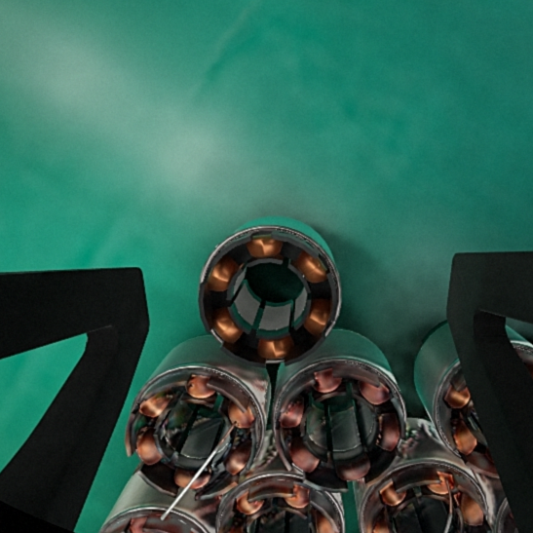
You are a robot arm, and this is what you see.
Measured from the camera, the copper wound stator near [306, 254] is 13cm away.
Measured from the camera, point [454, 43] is 16cm away.
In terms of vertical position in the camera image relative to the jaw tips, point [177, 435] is further down.
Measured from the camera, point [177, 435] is 15cm away.
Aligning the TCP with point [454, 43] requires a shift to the right.
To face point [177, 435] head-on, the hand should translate 4cm to the left and 7cm down.
